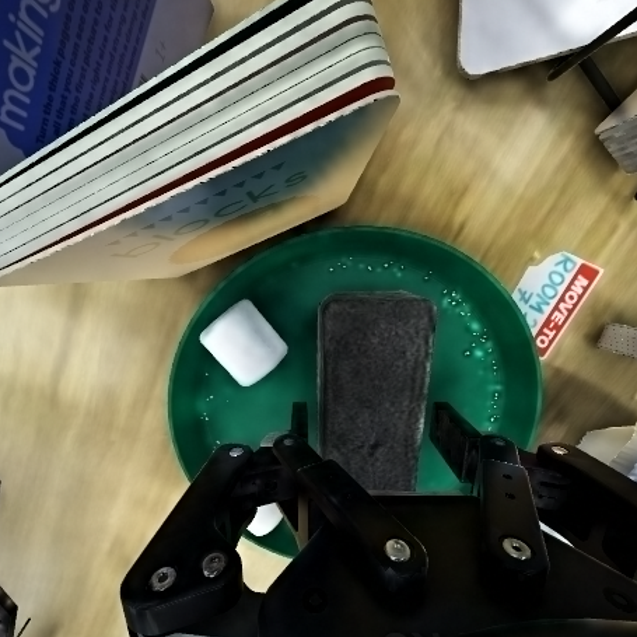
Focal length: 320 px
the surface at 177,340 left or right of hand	Left.
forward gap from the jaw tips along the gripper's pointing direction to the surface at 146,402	1.2 cm.
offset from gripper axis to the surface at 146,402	12.3 cm to the left, then 0.2 cm up.
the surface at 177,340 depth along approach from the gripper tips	1.2 cm.
